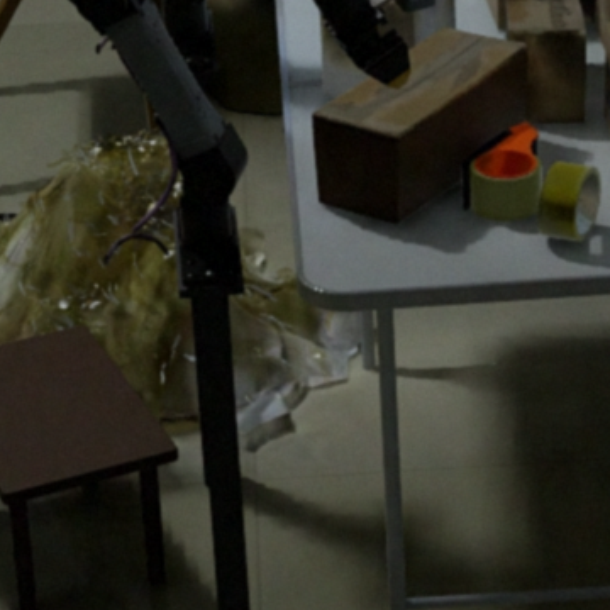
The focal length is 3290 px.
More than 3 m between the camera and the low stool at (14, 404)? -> yes
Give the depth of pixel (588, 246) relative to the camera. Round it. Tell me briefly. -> 4.1 m.
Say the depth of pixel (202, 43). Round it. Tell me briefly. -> Around 4.6 m.
